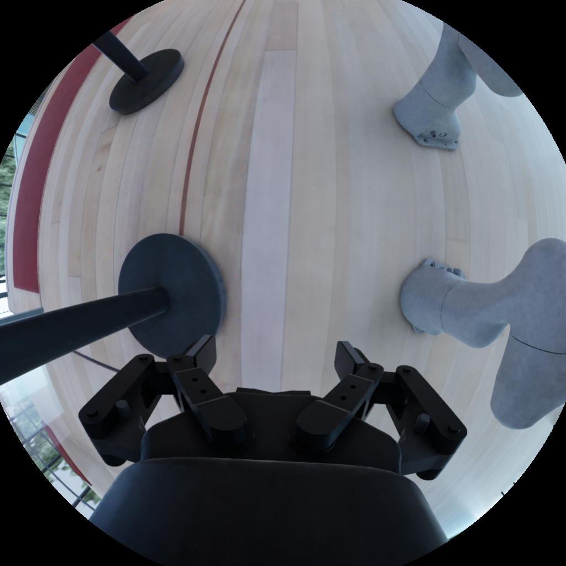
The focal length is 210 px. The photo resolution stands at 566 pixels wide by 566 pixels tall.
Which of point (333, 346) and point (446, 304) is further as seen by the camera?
point (333, 346)

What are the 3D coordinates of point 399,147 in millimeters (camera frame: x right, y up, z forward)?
(298, 345, 405)

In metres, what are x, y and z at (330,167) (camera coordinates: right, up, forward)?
(0.108, 0.262, 0.425)

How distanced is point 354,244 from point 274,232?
0.178 meters

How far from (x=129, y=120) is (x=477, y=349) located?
54.10 inches

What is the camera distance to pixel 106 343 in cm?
51.9

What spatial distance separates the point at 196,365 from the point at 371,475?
0.340 feet

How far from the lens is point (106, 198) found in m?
0.460

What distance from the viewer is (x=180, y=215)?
455 mm

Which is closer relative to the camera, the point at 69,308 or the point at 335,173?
the point at 69,308

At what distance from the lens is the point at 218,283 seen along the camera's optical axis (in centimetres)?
43.0

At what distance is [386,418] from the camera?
49.4 centimetres

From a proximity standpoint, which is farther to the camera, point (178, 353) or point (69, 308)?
point (178, 353)

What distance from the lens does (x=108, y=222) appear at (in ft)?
1.537

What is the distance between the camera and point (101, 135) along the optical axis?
0.433m

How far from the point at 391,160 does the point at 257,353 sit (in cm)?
57.8

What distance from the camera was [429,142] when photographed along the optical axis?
38.2cm

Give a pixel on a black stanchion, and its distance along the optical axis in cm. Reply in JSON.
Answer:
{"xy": [169, 309], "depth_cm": 43.6}
